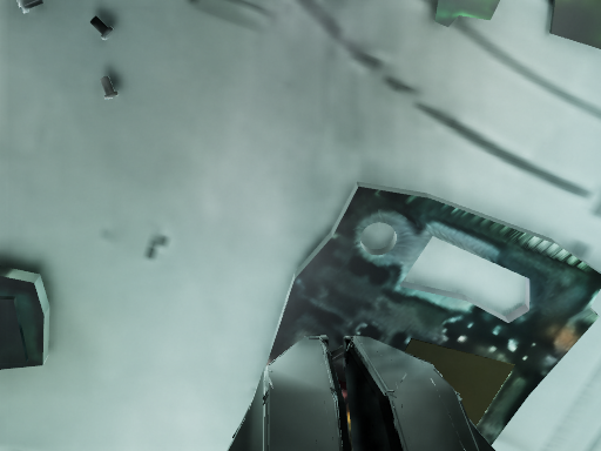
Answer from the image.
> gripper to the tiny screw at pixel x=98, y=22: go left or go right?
Left
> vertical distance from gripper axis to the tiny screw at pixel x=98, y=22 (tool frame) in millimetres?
Up: 44 millimetres
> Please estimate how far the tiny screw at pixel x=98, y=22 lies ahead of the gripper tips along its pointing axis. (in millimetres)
25 millimetres
